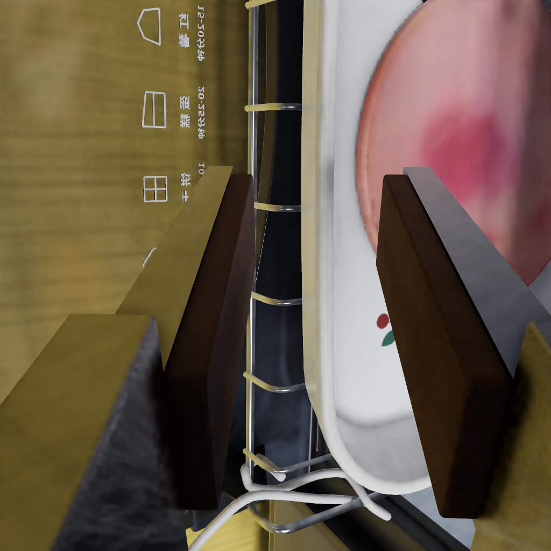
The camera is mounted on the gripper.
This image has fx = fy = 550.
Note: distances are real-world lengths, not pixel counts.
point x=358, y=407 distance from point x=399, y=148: 2.5 in
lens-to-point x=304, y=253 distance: 4.6 in
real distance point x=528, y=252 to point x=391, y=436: 2.6 in
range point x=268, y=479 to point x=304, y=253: 3.8 in
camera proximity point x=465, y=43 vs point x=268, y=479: point x=465, y=43
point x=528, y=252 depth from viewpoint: 6.2 in
